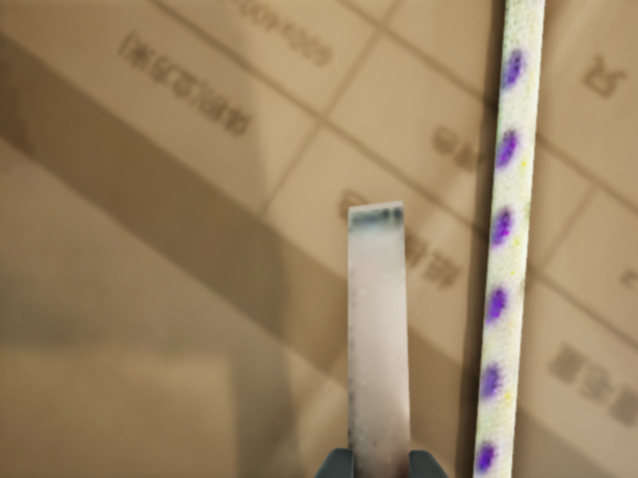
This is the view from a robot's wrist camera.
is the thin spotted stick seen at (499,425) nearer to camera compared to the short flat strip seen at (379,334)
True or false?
False.

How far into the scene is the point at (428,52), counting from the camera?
5.9 inches.

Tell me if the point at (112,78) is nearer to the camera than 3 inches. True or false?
False.

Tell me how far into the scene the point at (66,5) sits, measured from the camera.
6.2 inches.

